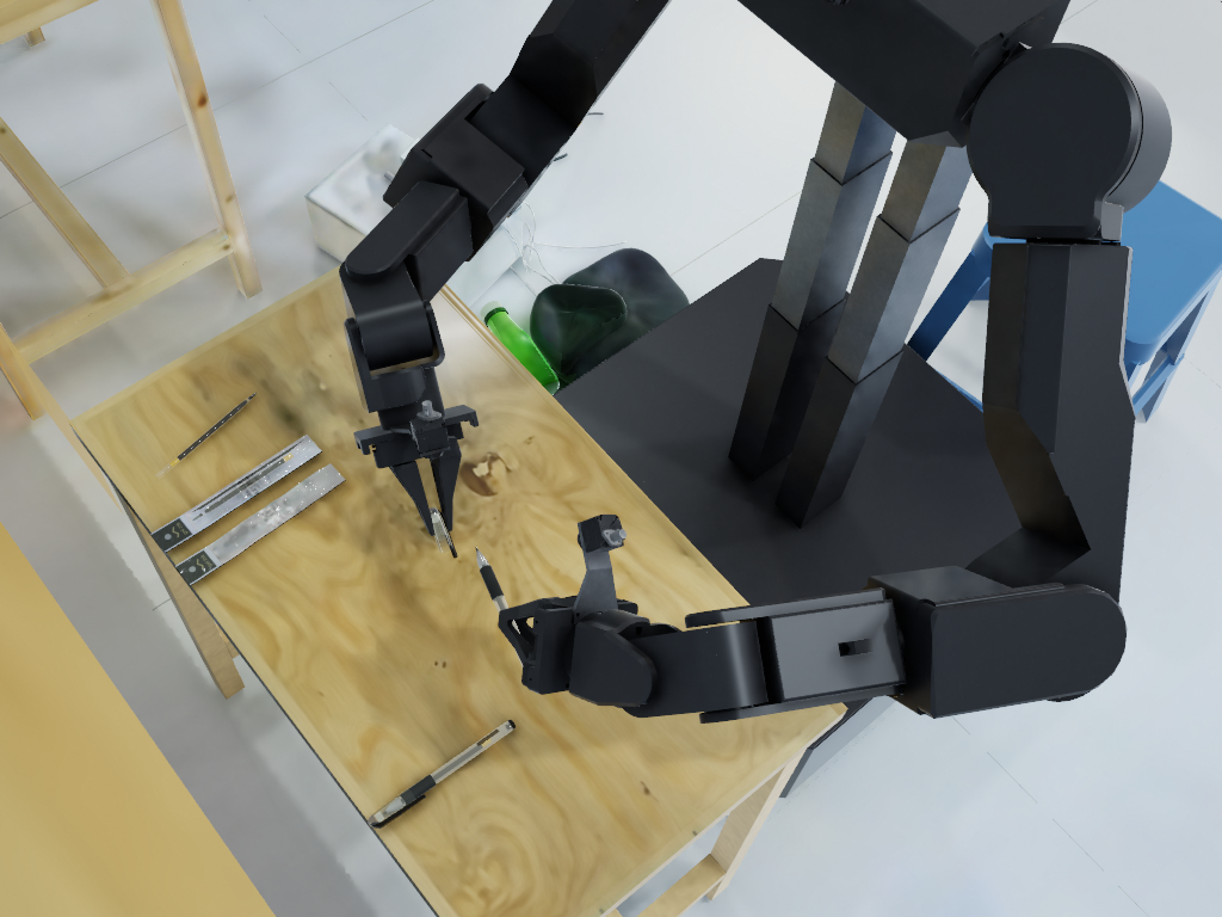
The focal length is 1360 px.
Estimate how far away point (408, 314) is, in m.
1.144
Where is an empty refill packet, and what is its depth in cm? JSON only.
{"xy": [229, 551], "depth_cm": 125.9}
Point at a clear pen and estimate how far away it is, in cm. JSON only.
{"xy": [451, 764], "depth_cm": 116.3}
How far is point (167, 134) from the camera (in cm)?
244.0
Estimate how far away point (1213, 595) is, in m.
2.096
